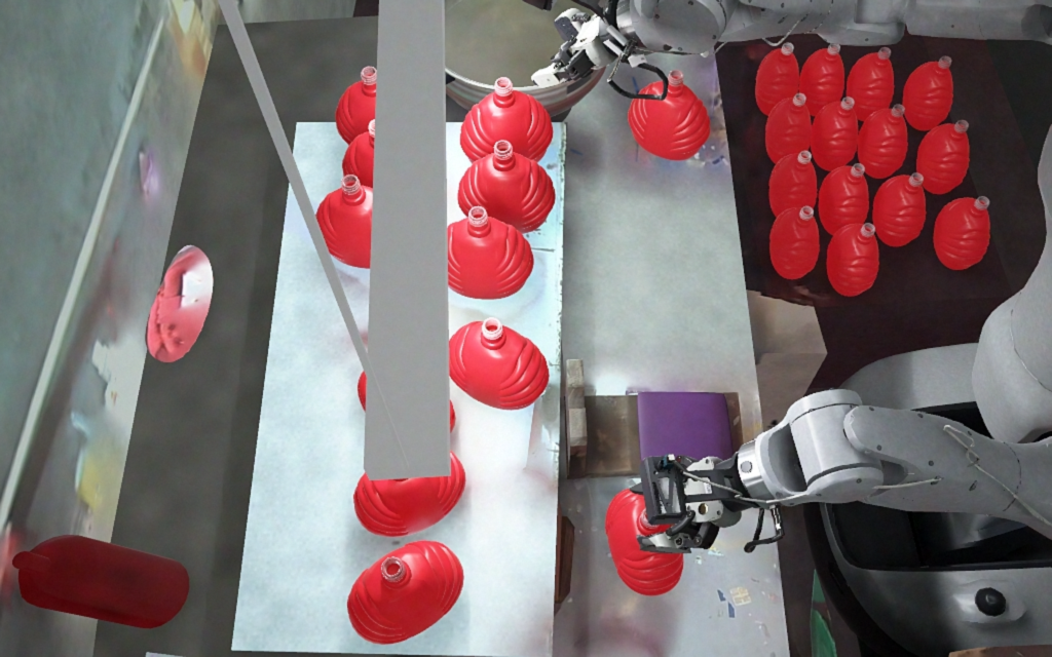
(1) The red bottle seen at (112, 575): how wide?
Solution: Something like 0.09 metres.
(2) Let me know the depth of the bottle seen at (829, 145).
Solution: The depth is 1.91 metres.
